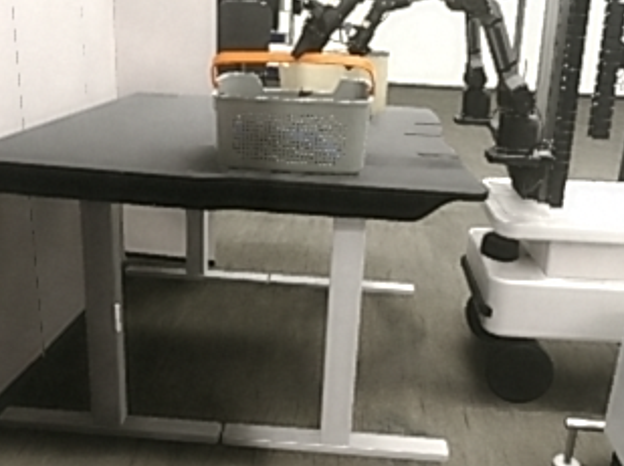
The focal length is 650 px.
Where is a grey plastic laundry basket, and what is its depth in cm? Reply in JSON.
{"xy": [356, 113], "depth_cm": 141.9}
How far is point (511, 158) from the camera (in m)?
1.585
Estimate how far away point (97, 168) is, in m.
1.431
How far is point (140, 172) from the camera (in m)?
1.417
